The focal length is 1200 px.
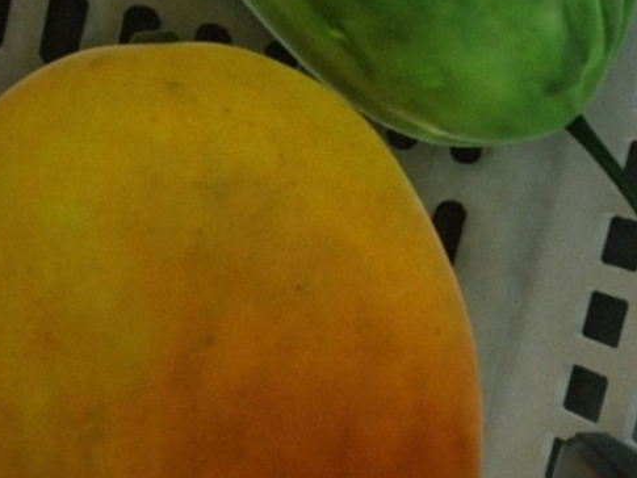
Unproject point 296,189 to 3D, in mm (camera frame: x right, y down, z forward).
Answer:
(-2, -5, 115)

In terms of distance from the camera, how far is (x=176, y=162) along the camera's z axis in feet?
0.37

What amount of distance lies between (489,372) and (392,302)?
0.06 m

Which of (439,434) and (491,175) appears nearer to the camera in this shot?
(439,434)

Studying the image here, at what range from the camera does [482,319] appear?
6.83 inches

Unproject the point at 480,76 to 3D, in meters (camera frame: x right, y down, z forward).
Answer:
(0.017, -0.017, 0.129)

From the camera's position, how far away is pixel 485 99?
13.2cm

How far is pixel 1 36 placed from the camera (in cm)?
16.1

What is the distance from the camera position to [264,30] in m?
0.16

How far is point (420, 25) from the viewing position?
126mm

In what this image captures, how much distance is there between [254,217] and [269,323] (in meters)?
0.01

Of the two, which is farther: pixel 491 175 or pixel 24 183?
pixel 491 175

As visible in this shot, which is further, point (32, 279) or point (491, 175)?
point (491, 175)

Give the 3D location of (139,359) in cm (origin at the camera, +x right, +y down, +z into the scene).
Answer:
(-1.6, 1.1, 11.1)

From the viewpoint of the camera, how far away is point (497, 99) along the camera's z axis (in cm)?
13.2

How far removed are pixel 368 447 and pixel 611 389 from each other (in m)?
0.05

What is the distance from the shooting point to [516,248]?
173 mm

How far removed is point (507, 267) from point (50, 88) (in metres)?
0.08

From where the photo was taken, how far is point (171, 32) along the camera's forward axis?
12.8cm

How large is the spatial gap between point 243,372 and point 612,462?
0.04 metres

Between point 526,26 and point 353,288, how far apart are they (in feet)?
0.11
